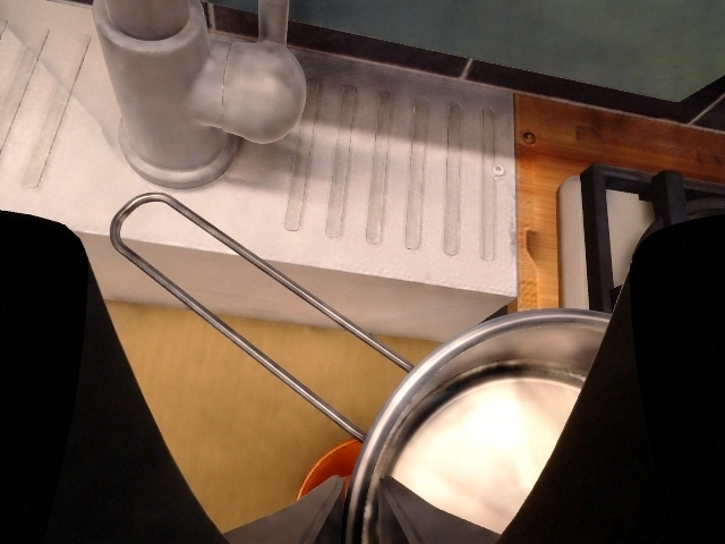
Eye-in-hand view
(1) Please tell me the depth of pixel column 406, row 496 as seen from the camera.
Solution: About 3.5 inches from the camera.
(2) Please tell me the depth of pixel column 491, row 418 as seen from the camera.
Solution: About 5.4 inches from the camera.
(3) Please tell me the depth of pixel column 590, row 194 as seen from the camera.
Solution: About 10.1 inches from the camera.
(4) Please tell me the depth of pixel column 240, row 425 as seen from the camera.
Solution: About 11.8 inches from the camera.
